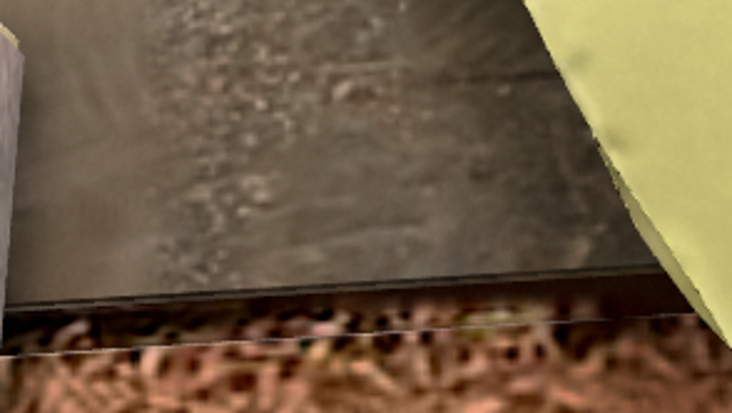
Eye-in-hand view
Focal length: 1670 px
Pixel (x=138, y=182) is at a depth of 32.3 cm.
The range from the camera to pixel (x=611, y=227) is 31.2 cm.
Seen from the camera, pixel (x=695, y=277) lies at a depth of 27.2 cm.
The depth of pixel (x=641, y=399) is 30.5 cm.
